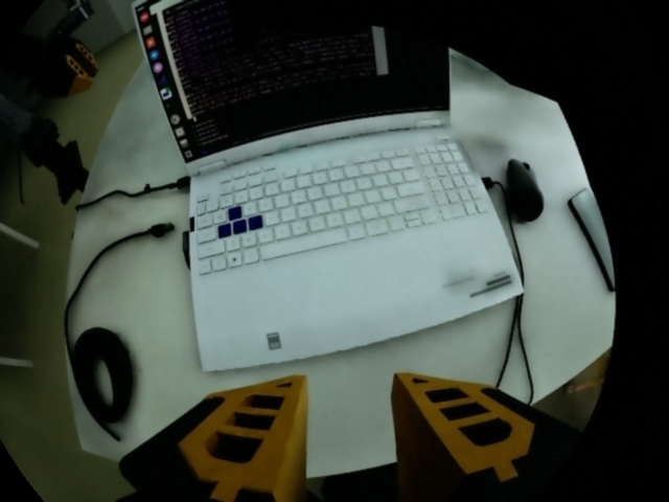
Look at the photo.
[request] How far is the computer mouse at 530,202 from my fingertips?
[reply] 315 millimeters.
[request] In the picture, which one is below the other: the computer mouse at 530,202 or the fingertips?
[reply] The fingertips.
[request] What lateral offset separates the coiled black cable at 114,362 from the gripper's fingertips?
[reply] 279 millimeters to the left.
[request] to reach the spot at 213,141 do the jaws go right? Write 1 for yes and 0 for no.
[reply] 0
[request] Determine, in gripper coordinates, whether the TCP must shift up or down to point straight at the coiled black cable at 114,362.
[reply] Down.
